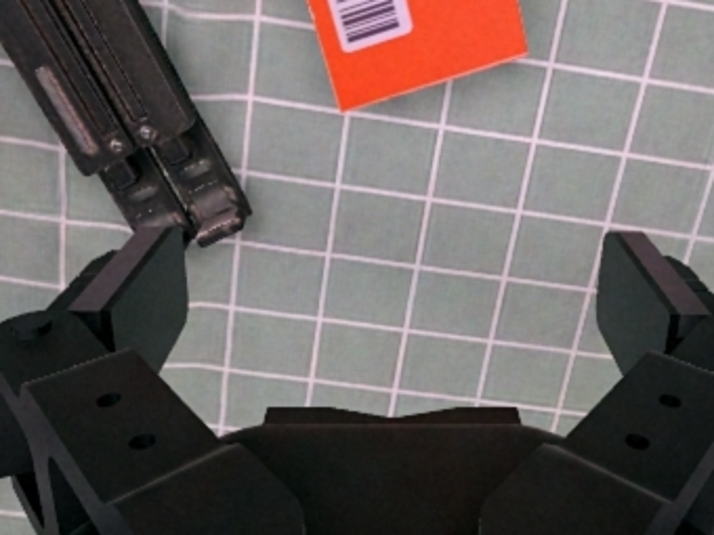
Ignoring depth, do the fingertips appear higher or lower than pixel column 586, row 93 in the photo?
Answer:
The fingertips are lower in the photo.
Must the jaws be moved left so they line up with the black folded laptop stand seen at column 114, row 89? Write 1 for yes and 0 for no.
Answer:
1
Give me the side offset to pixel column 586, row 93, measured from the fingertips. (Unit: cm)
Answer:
Maybe 9.3 cm to the right.
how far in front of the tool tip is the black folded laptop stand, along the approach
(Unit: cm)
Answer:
Close to 19.2 cm.
